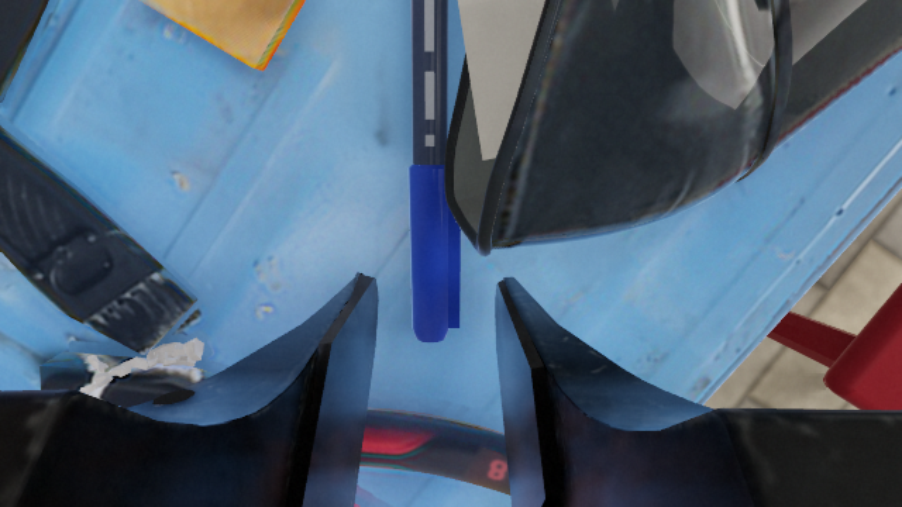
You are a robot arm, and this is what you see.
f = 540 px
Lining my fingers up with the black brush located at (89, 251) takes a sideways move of 98 mm to the left.
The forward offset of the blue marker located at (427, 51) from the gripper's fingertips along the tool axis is 45 mm.
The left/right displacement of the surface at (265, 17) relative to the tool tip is 43 mm to the left.
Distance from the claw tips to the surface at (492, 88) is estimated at 50 mm.
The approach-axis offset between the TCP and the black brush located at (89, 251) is 11 mm.
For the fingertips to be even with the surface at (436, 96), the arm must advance 38 mm.
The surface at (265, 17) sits 139 mm from the camera.
